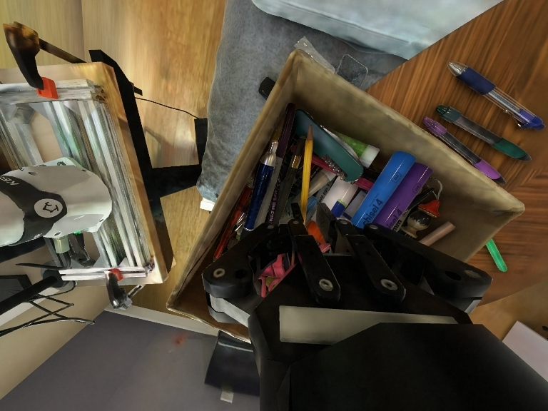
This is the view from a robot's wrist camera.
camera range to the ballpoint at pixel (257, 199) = 16.0 cm
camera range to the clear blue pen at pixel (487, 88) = 18.2 cm
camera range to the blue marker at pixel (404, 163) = 14.7 cm
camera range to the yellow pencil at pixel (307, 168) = 15.5 cm
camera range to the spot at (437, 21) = 41.9 cm
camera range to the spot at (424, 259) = 8.9 cm
